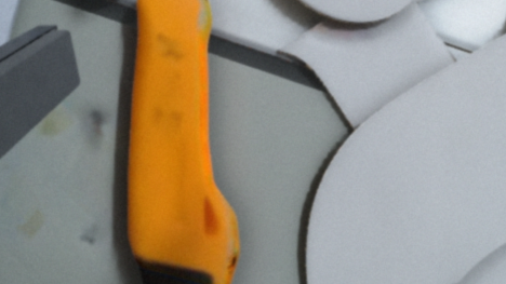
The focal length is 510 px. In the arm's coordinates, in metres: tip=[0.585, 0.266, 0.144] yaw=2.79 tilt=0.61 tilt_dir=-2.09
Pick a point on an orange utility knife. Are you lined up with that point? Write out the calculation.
Orange utility knife: pixel (177, 194)
Spot straight below the gripper: (280, 130)
Gap right in the picture ≈ -0.044 m
Gap up in the picture ≈ -0.029 m
Picture right, in the arm's axes = (cos(yaw), sin(yaw)) = (cos(2.79), sin(2.79)) = (-0.939, 0.344)
Picture up, in the arm's axes = (-sin(yaw), cos(yaw)) = (-0.344, -0.939)
Move = gap right * picture right + gap up * picture up = -0.044 * (-0.939, 0.344) + (-0.029) * (-0.344, -0.939) = (0.051, 0.012) m
New position = tip + move = (0.585, 0.266) + (0.051, 0.012) = (0.636, 0.278) m
Length of the move = sqrt(0.051^2 + 0.012^2) = 0.052 m
Lined up (within 0.02 m)? 0.052 >= 0.02, so no
